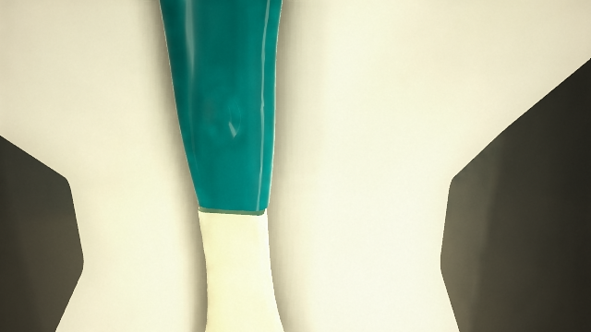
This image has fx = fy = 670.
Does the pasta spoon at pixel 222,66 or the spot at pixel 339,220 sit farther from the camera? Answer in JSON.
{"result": "spot at pixel 339,220"}
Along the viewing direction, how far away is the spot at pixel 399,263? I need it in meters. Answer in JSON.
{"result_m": 0.13}
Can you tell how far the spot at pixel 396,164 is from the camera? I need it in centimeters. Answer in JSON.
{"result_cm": 12}
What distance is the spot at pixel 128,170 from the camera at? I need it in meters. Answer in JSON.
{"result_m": 0.12}
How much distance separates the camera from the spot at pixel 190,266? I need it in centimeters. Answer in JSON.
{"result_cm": 13}
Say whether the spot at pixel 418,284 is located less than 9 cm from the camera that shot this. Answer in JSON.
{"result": false}
